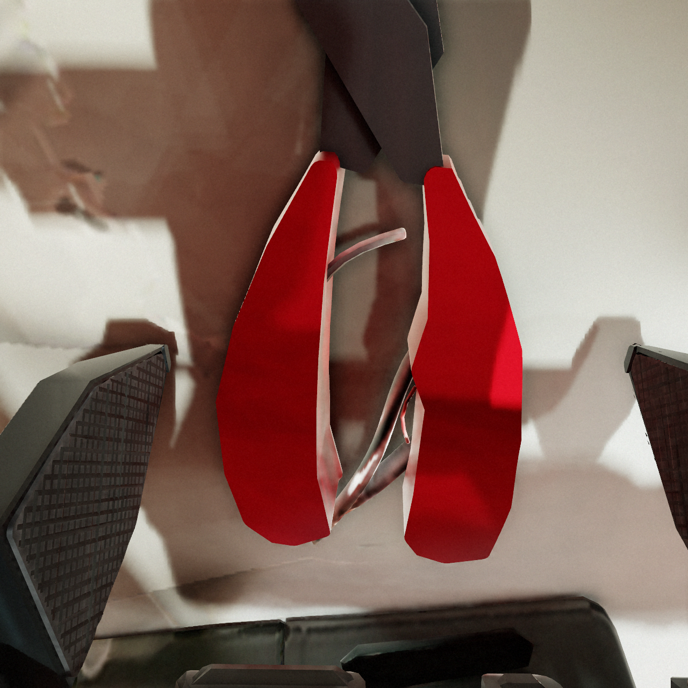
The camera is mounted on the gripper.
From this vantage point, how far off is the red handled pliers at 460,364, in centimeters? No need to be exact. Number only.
10
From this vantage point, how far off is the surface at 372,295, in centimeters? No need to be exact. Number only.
11
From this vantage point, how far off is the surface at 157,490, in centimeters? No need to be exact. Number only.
15
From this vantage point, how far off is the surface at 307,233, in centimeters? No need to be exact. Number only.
9
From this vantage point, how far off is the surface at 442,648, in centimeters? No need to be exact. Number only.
19
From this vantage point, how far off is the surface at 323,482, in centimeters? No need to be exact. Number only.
12
